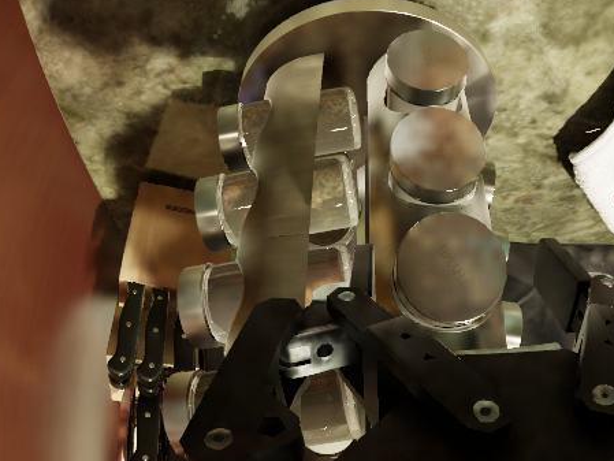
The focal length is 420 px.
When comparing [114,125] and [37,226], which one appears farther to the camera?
[114,125]

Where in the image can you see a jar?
(223, 281)

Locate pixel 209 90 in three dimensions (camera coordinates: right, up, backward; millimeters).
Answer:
(-79, 110, -315)

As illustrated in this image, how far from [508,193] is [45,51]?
469 mm

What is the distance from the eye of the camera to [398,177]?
180 millimetres

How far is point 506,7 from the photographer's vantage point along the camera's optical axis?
0.227m

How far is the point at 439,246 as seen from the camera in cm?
15.1

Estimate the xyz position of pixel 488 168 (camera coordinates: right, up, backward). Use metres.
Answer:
(0.131, 0.045, -0.280)

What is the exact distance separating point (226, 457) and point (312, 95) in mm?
202

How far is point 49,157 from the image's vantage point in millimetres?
324

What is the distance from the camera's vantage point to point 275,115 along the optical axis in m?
0.235

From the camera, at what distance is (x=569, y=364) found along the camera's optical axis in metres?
0.080

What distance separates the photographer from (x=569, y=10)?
21.8cm

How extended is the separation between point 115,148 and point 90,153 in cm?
3.4

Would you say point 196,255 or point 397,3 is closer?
point 397,3

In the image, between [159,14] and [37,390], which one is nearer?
[159,14]

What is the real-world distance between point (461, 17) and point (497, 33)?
3.1 cm

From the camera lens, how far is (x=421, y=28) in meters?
0.224
